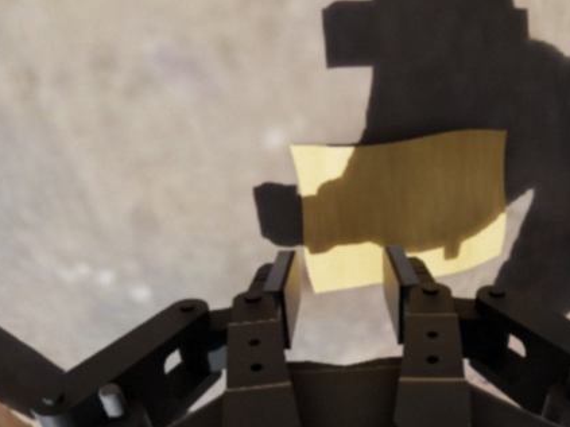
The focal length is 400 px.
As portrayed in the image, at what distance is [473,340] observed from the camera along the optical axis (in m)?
0.100

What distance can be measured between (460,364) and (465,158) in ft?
0.435

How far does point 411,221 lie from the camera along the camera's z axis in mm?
185

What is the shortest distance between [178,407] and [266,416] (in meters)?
0.051

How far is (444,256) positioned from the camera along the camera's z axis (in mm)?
196

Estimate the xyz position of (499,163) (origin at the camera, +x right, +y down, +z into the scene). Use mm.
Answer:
(108, -24, 181)

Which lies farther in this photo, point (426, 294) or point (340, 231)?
point (340, 231)

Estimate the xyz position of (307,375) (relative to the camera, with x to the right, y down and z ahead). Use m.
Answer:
(0.004, 0.034, 0.081)

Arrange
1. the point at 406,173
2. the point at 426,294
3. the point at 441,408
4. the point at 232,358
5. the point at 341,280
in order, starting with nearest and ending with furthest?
1. the point at 441,408
2. the point at 232,358
3. the point at 426,294
4. the point at 406,173
5. the point at 341,280

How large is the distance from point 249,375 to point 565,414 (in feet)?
0.210

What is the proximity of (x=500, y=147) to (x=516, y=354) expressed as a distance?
116 mm

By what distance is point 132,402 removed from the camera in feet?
0.269

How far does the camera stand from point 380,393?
0.072m

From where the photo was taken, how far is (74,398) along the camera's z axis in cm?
7.2

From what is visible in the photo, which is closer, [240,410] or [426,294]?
[240,410]

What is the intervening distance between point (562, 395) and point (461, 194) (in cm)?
13.1

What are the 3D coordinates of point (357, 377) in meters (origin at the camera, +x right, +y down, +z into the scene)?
(0.014, 0.034, 0.078)

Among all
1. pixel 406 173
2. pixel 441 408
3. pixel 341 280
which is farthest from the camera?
pixel 341 280

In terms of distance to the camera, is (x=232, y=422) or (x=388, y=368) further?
(x=388, y=368)

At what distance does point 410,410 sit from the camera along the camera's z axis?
0.056 metres

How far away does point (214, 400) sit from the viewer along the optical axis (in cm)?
7.5

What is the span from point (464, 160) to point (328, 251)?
0.257 feet

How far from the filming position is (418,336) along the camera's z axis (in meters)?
0.079
